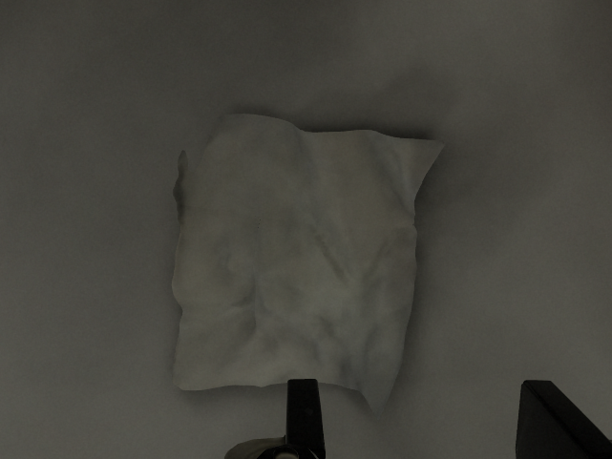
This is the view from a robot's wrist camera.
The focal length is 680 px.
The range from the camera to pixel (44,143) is 31.8 centimetres.
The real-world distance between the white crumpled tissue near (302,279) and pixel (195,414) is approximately 8.9 centimetres.
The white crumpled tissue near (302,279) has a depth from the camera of 26.7 centimetres.
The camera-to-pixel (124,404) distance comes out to 32.0 centimetres.
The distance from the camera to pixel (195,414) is 30.4 centimetres.
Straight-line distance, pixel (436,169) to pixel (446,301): 4.8 centimetres.
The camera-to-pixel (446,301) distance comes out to 25.3 centimetres.
